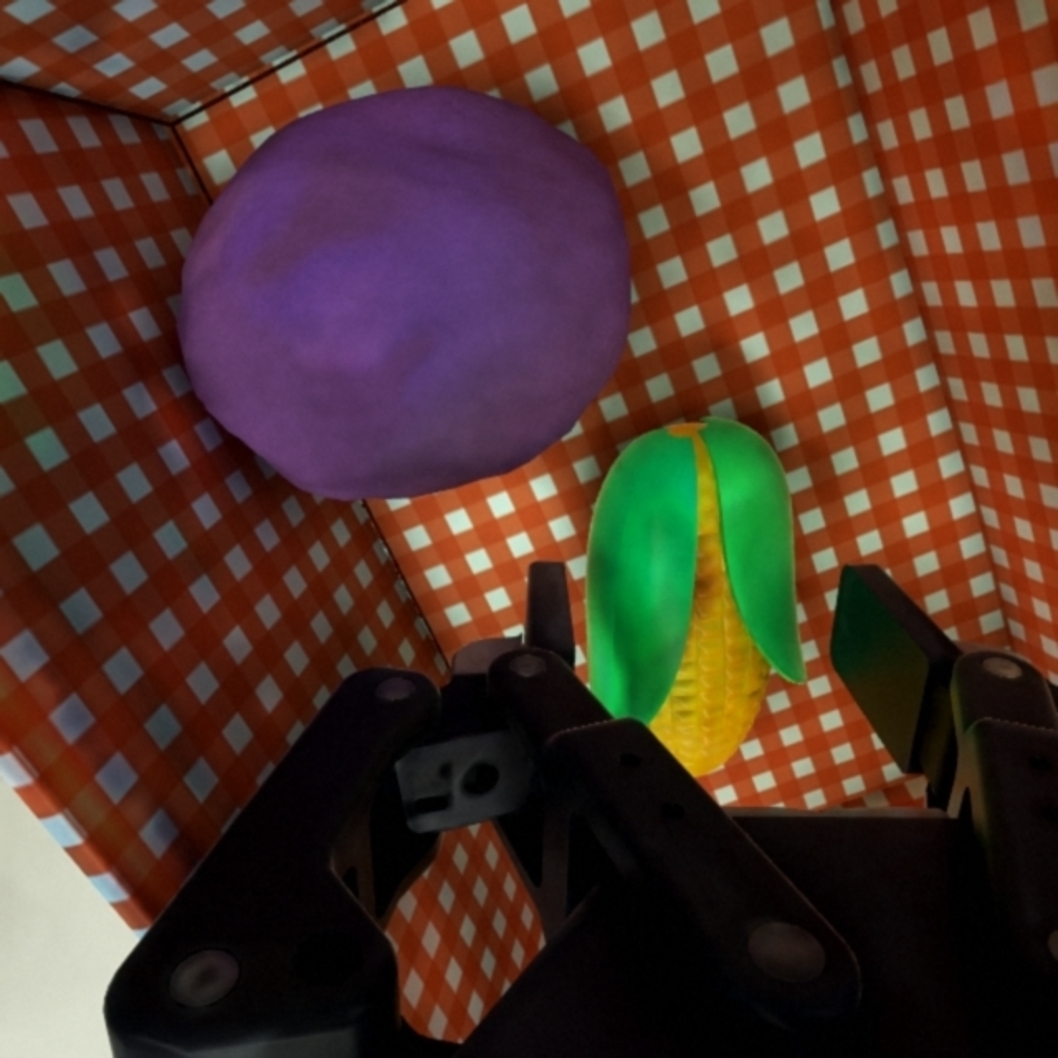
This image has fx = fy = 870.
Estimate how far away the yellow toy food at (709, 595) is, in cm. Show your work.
Physical size: about 4.3 cm
Edge pixels: (585, 606), (794, 588)
Size in the image = sqrt((794 - 585)^2 + (606 - 588)^2) = 210 px
Distance = focal length * physical size / size in the image = 870 * 4.3 / 210 = 17.8 cm
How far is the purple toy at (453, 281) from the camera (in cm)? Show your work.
Physical size: about 7.2 cm
Edge pixels: (180, 344), (627, 242)
Size in the image = sqrt((627 - 180)^2 + (344 - 242)^2) = 458 px
Distance = focal length * physical size / size in the image = 870 * 7.2 / 458 = 13.7 cm
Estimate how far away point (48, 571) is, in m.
0.12
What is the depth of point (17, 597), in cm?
11.5
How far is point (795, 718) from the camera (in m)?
0.22
